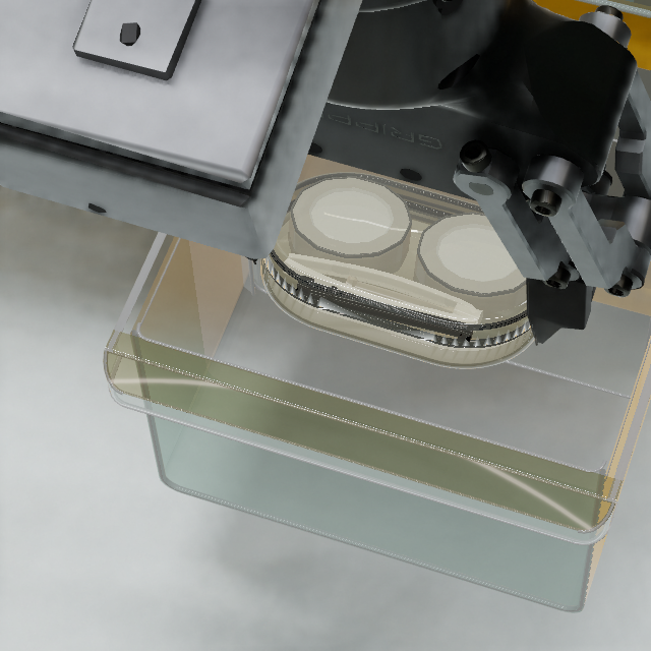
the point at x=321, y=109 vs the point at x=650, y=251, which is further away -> point at x=650, y=251
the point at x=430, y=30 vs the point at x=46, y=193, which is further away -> point at x=430, y=30
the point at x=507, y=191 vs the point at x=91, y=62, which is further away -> point at x=507, y=191
